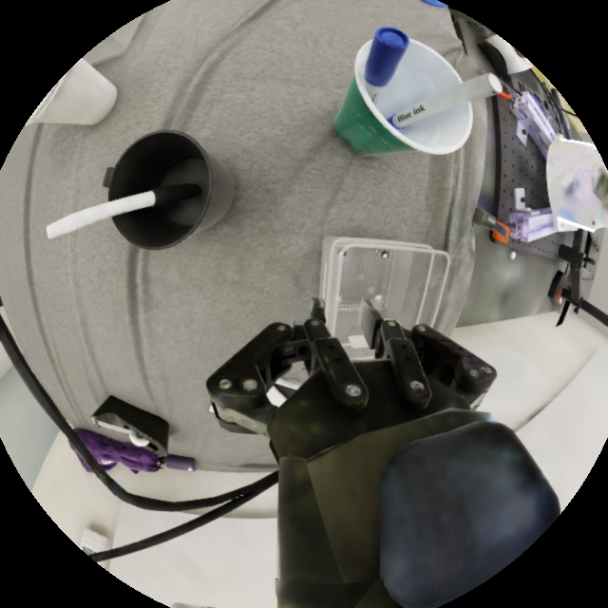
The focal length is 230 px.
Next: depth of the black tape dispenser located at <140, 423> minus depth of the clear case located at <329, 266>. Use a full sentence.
Along the optical axis, the black tape dispenser located at <140, 423> is offset behind the clear case located at <329, 266> by 12 cm.
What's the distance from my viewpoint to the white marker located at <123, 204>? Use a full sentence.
By my estimate, the white marker located at <123, 204> is 11 cm from the camera.
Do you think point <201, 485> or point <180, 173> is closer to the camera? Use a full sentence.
Of point <201, 485> and point <180, 173>, the camera is closer to point <180, 173>.
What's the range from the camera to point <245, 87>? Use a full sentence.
The distance from the camera to point <245, 87> is 16 cm.
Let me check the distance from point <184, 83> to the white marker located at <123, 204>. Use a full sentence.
Taking depth into account, point <184, 83> and the white marker located at <123, 204> are 18 cm apart.
